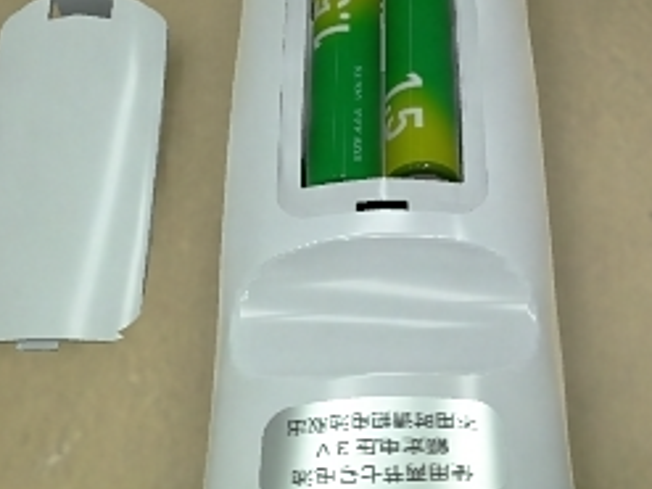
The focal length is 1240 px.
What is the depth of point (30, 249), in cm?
17.6
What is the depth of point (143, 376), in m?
0.168
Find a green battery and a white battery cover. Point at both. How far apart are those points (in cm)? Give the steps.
Green battery: pixel (407, 17), depth: about 17.9 cm
White battery cover: pixel (67, 181), depth: about 18.2 cm
Difference across the image: about 5.5 cm
Depth difference = 18.2 - 17.9 = 0.3 cm
Straight-line distance = sqrt(difference across the image^2 + depth difference^2) = sqrt(5.5^2 + 0.3^2) = 5.5 cm
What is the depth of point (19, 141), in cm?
18.6
